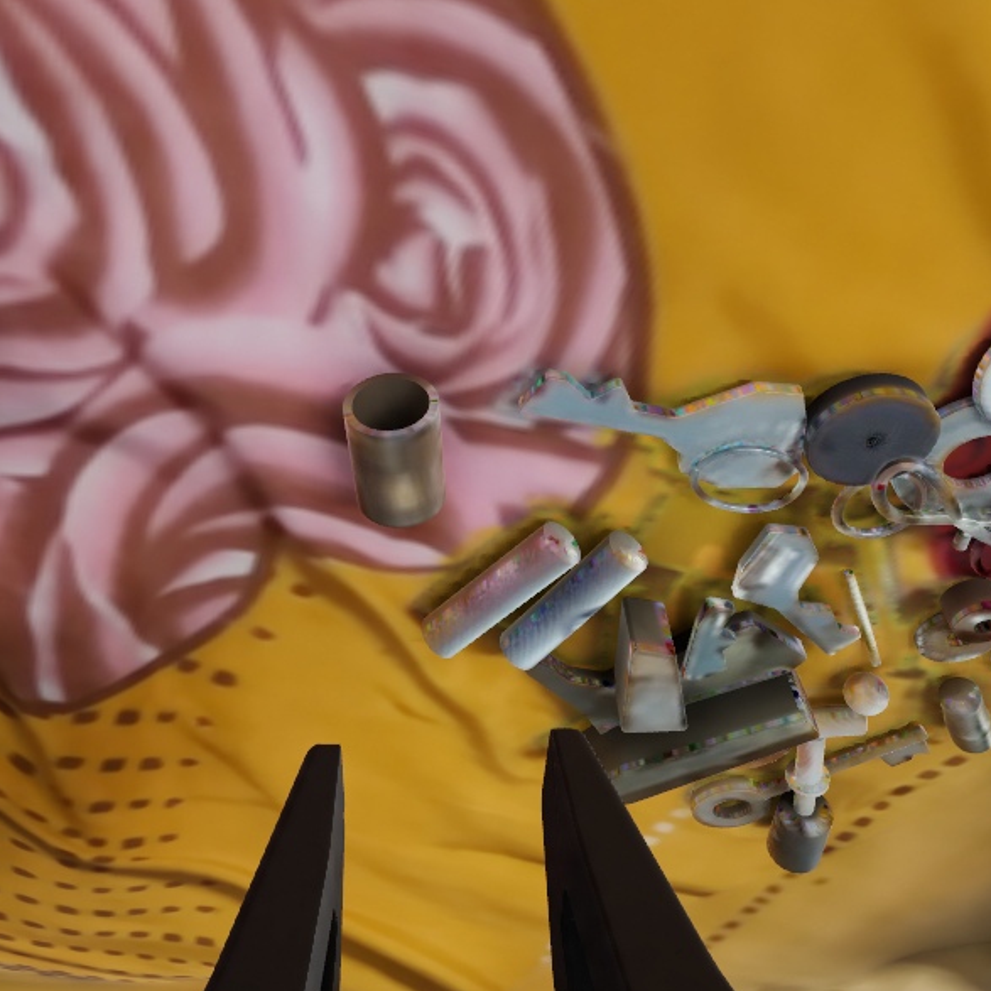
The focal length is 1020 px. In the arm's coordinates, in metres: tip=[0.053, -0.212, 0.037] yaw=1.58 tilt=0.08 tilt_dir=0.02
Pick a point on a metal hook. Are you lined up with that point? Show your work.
Metal hook: pixel (954, 514)
Where the gripper would land: (433, 432)
Error right in the picture: about 0.090 m
Error up in the picture: about -0.025 m
Picture right, in the arm's axes = (cos(yaw), sin(yaw)) = (cos(1.58), sin(1.58)) = (-0.009, 1.000)
Picture up, in the arm's axes = (-sin(yaw), cos(yaw)) = (-1.000, -0.009)
Move = error right * picture right + error up * picture up = 0.090 * (-0.009, 1.000) + (-0.025) * (-1.000, -0.009) = (0.024, 0.090) m
New position = tip + move = (0.053, -0.212) + (0.024, 0.090) = (0.077, -0.122) m
Distance to move = sqrt(0.024^2 + 0.090^2) = 0.093 m
Lined up (within 0.02 m)? 0.093 >= 0.02, so no
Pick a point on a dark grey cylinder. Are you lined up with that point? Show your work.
Dark grey cylinder: pixel (802, 823)
Where the gripper would land: (433, 432)
Error right in the picture: about 0.088 m
Error up in the picture: about -0.125 m
Picture right, in the arm's axes = (cos(yaw), sin(yaw)) = (cos(1.58), sin(1.58)) = (-0.009, 1.000)
Picture up, in the arm's axes = (-sin(yaw), cos(yaw)) = (-1.000, -0.009)
Move = error right * picture right + error up * picture up = 0.088 * (-0.009, 1.000) + (-0.125) * (-1.000, -0.009) = (0.124, 0.089) m
New position = tip + move = (0.053, -0.212) + (0.124, 0.089) = (0.177, -0.123) m
Distance to move = sqrt(0.124^2 + 0.089^2) = 0.153 m
Lined up (within 0.02 m)? 0.153 >= 0.02, so no
